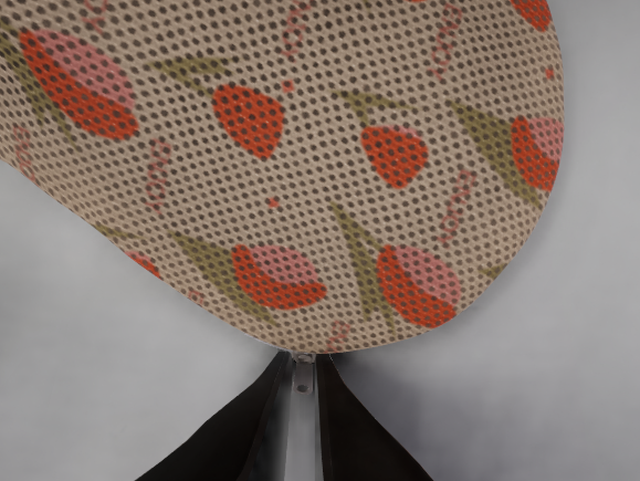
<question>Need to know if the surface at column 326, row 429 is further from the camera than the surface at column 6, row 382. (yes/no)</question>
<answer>No.</answer>
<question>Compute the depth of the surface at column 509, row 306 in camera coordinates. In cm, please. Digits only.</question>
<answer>12.7</answer>
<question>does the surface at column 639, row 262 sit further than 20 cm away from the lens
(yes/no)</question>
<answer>No.</answer>
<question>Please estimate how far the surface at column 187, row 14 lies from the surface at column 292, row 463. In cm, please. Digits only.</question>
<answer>18.1</answer>
